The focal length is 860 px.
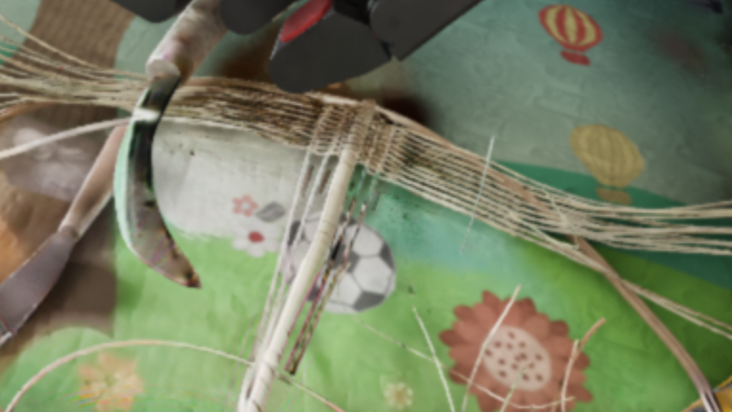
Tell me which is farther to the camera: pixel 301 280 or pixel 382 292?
pixel 382 292

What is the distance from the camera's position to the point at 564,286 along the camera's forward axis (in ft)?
2.042

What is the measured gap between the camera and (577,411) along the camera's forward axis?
562 millimetres

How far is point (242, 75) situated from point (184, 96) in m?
0.062

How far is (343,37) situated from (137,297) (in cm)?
23.4

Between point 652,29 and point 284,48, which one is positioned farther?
point 652,29

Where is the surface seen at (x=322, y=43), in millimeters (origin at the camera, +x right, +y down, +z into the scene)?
(-20, -75, 393)

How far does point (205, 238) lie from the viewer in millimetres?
570

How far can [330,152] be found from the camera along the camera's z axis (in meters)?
0.632

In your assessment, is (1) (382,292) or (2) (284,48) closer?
(2) (284,48)

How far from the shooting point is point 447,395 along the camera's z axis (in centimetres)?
54.4

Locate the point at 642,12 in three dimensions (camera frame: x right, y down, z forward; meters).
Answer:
(0.266, -0.190, 0.868)

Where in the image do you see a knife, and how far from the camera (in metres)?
(33, 290), 0.505 metres

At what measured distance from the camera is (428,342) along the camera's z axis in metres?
0.565

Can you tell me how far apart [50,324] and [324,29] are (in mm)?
255

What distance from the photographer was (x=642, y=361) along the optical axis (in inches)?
23.57

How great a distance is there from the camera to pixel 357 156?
2.060 feet

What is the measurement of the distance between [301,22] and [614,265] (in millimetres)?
347
